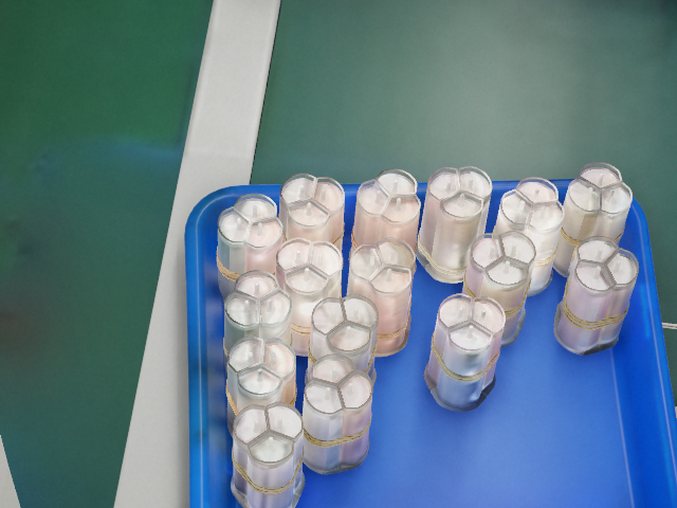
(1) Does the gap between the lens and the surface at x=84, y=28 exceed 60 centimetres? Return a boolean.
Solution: true
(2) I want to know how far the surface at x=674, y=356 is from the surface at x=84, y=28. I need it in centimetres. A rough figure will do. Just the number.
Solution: 40
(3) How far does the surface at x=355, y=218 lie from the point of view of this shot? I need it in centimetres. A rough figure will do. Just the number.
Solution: 99
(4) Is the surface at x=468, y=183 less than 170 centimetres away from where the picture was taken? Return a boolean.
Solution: true
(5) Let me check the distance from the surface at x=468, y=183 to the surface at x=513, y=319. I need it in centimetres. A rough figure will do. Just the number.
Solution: 8
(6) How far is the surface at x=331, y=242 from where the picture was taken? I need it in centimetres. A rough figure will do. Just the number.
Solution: 100
